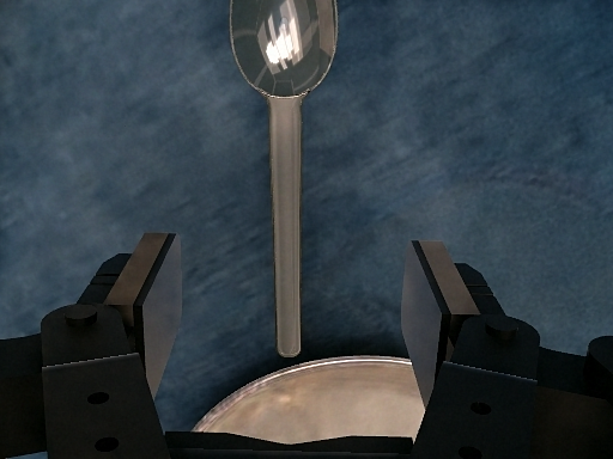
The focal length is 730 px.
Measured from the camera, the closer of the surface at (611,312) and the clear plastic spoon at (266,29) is the clear plastic spoon at (266,29).
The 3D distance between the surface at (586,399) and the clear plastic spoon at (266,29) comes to 0.140 m.
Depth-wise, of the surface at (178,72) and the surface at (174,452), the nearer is the surface at (174,452).
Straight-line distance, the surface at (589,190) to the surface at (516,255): 0.030 m.
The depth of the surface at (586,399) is 0.107 m.
